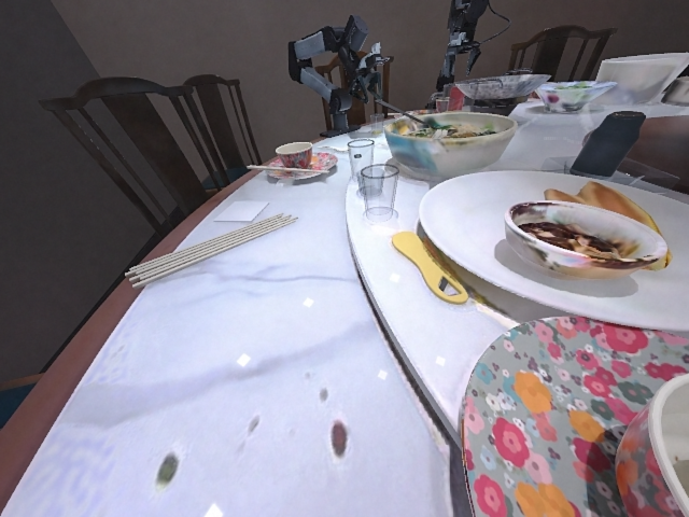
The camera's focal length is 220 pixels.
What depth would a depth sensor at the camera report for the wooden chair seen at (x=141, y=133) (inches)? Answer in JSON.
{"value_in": 32.5}
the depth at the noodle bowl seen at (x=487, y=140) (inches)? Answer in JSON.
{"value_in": 14.6}
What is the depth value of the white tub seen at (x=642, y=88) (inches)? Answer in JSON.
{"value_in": 28.1}
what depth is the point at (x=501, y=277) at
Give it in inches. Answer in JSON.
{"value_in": 7.8}
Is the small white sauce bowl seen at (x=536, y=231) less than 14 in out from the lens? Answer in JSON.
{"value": true}
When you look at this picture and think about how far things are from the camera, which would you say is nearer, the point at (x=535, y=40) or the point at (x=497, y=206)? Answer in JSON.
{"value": "point at (x=497, y=206)"}
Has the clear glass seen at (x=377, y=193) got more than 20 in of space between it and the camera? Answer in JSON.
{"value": false}
